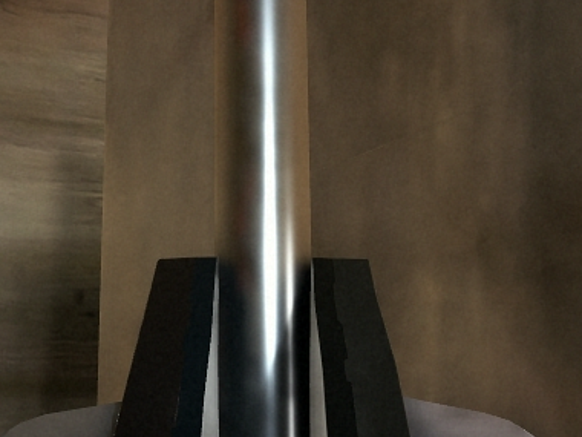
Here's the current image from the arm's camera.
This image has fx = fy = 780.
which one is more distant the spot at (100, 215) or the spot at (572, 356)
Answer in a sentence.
The spot at (100, 215) is deeper.
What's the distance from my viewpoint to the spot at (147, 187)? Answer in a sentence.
It's roughly 263 mm from the lens.
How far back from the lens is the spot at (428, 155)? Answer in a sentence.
I'd estimate 112 mm.
